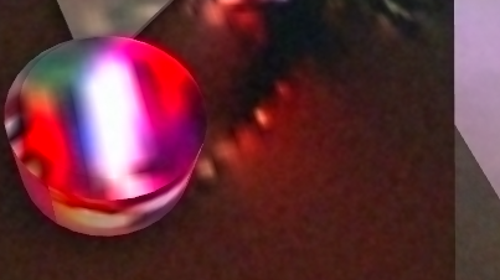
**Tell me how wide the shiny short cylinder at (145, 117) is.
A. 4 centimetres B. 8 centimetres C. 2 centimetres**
A

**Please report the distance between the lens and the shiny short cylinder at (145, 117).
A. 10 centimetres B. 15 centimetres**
A

